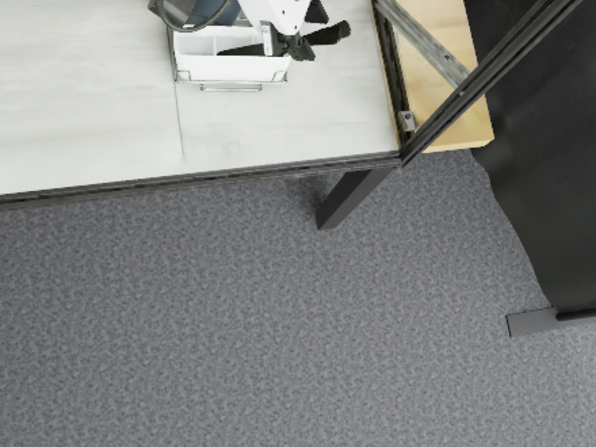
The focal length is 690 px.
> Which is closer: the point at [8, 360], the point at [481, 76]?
the point at [481, 76]
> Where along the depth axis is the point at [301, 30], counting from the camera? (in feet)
approx. 3.4 feet
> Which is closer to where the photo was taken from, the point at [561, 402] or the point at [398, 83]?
the point at [398, 83]
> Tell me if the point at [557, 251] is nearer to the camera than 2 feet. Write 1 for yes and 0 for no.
0
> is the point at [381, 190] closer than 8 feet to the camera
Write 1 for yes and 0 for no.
1
